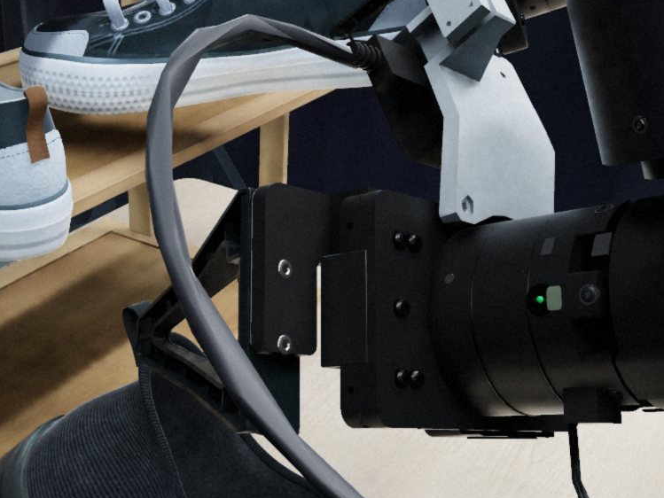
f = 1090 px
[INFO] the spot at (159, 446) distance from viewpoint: 408 mm
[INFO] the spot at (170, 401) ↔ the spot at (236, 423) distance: 165 mm
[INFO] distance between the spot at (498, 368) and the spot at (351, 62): 100 mm
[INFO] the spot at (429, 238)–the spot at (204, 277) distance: 68 mm
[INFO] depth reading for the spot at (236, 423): 292 mm
